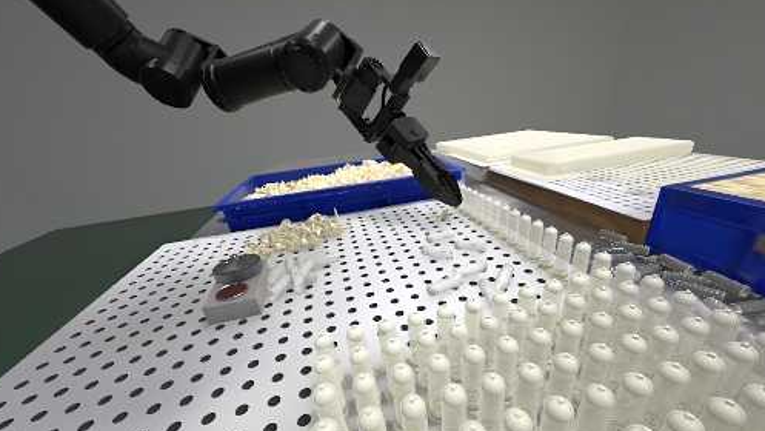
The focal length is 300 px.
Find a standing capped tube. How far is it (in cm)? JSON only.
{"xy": [545, 263], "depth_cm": 36.4}
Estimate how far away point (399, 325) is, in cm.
30.4
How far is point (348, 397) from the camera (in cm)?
23.4
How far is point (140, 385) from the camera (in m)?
0.268
